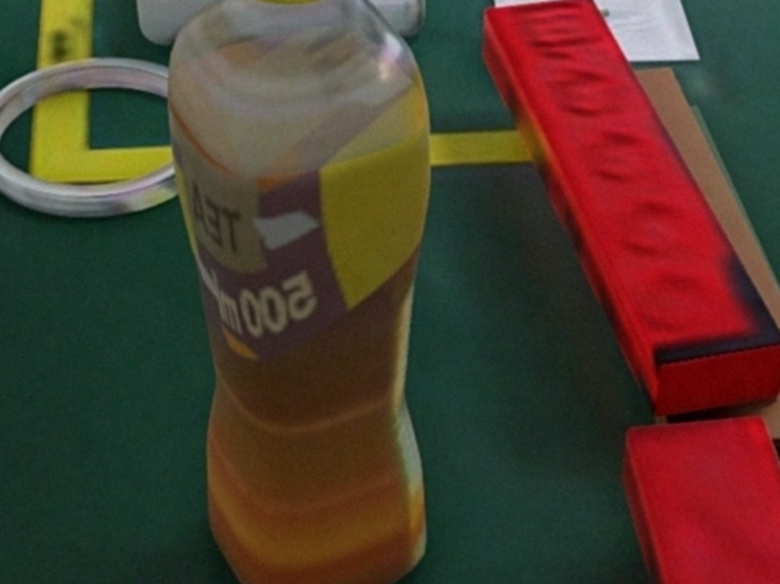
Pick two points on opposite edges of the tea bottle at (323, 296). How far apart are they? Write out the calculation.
True size: about 5.8 cm
Edge pixels: (203, 305), (412, 290)
Size in the image = sqrt((412 - 203)^2 + (305 - 290)^2) = 210 px
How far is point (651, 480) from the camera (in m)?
0.594
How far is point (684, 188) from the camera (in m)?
0.697
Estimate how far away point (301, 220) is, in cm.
50.7
